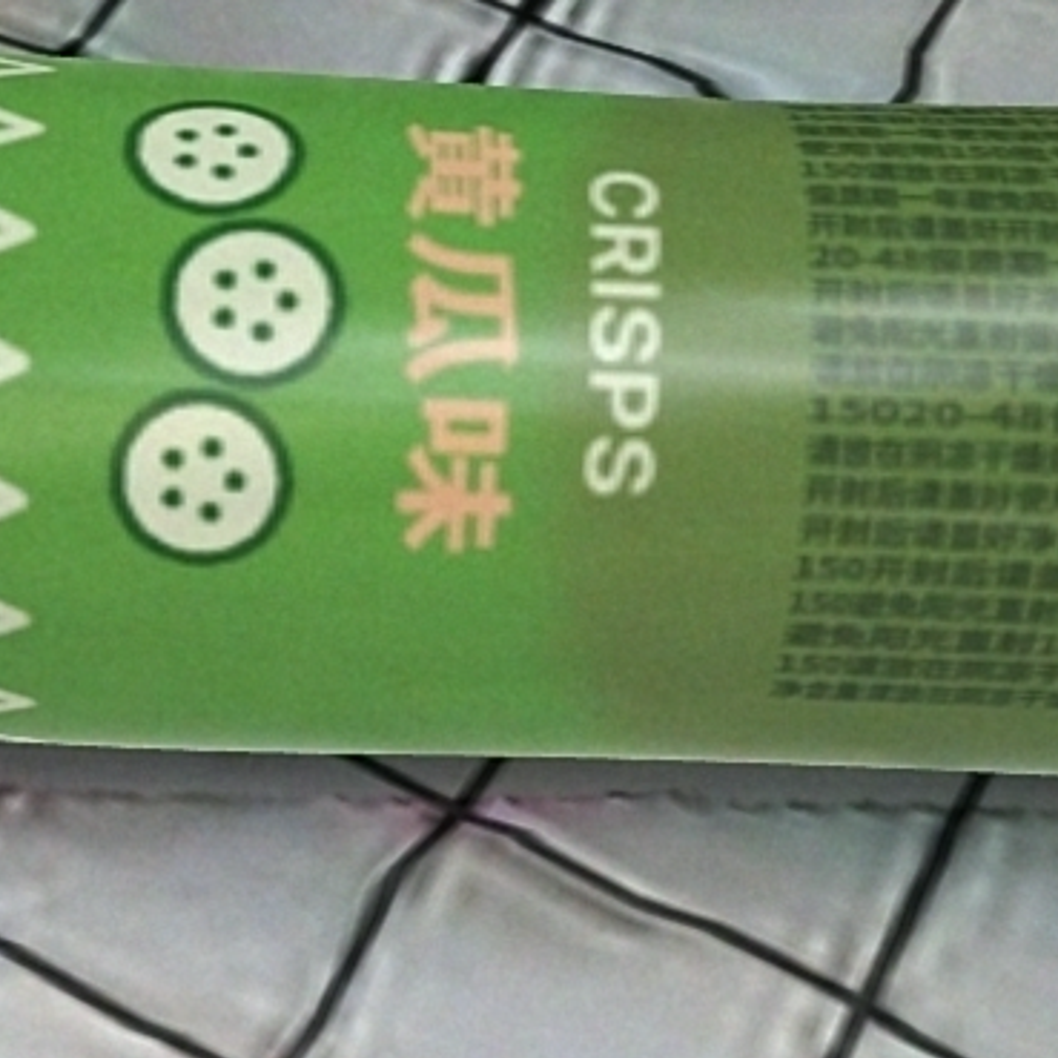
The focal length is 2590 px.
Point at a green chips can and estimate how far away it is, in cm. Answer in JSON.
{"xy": [18, 506], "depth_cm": 22.3}
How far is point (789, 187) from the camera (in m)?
0.226
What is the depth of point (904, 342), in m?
0.220
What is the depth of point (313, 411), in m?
0.221
